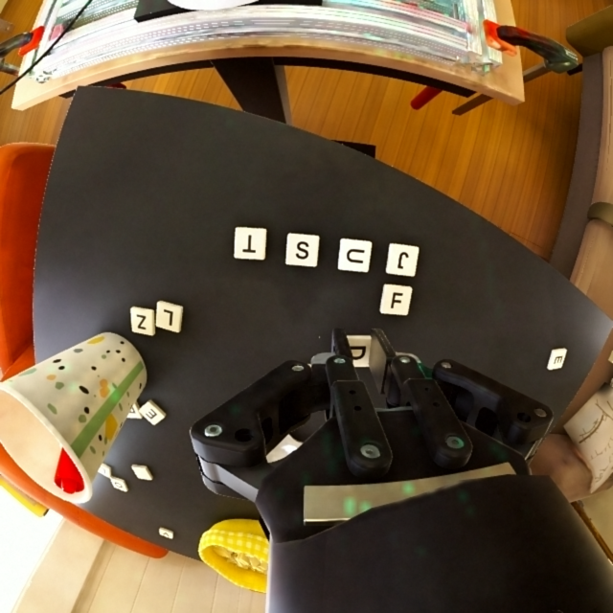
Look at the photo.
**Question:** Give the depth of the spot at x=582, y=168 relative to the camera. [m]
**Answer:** About 0.726 meters from the camera.

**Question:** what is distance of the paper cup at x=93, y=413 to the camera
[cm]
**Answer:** About 13.3 centimeters from the camera.

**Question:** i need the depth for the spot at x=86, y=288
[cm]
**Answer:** I'd say 19.1 centimeters.

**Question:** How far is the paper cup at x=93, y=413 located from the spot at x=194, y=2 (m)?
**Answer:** It's about 0.311 meters.

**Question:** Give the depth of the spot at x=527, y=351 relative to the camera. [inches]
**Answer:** Around 8.1 inches.

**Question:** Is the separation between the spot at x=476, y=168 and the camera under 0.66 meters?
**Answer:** no

